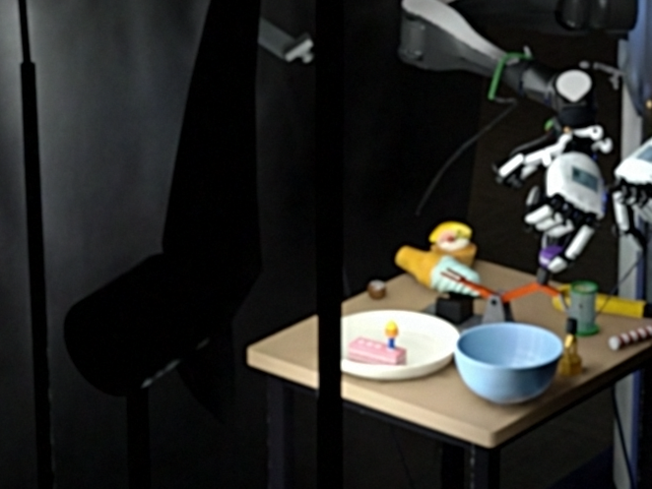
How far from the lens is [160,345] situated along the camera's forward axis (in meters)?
2.946

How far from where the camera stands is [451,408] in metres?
3.488

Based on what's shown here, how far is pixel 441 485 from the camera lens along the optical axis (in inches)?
161.95

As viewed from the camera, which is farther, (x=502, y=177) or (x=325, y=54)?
(x=502, y=177)

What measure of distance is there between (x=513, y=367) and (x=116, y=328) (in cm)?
70.6

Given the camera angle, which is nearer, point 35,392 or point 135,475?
point 135,475

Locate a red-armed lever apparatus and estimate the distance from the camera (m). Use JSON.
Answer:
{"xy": [461, 307], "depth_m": 3.709}

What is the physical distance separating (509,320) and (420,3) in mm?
542

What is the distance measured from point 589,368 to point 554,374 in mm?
145

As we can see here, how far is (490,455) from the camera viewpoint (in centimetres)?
346.7

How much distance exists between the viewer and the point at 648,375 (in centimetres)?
378.0

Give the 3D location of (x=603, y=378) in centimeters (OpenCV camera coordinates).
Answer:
(38.8, 18.8, 360.7)

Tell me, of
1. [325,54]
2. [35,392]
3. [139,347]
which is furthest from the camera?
[35,392]

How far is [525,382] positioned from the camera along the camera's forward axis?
344.5 centimetres

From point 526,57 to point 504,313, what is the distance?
1.387 feet

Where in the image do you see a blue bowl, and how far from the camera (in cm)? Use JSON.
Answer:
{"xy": [523, 362], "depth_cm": 356.3}

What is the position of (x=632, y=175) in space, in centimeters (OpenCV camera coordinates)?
(42.0, -9.4, 352.1)

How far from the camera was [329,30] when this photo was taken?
2.075m

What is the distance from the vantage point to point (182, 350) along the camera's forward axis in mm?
2988
